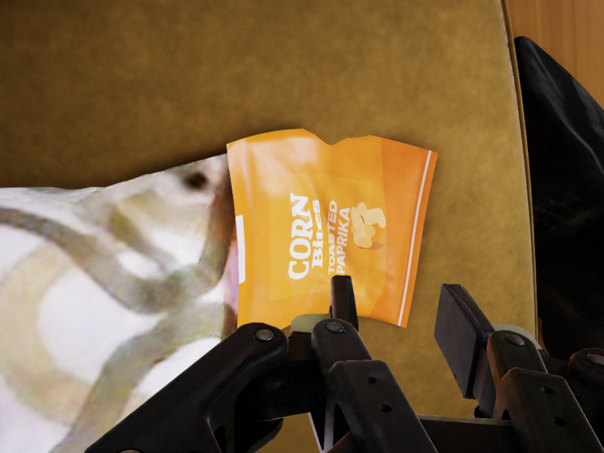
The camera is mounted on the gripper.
Give the depth of the point at column 571, row 110 relative to the camera. (in centimeters)
Approx. 57.4cm.
I want to know how far the point at column 365, row 58 is from the camera. (in centimeters)
Approx. 29.5cm.
need distance the point at column 365, row 58 to the point at column 178, row 409
(in centimeters)
Approx. 25.2cm.
Depth-wise, which is further back, the point at column 237, row 108 or the point at column 178, row 409?
The point at column 237, row 108.
quick q: the point at column 82, row 224 under 50cm from the cam?
Yes.
Based on this photo, what's the distance between the point at column 571, row 110 and the point at column 82, row 224 (centimeters)?
Approx. 55.3cm.
The point at column 213, row 359 — depth (centimeters)?
Approx. 10.8cm.
Work out how far the point at column 96, row 121 is from the camera's viewpoint. (in centimeters)
Approx. 29.9cm.
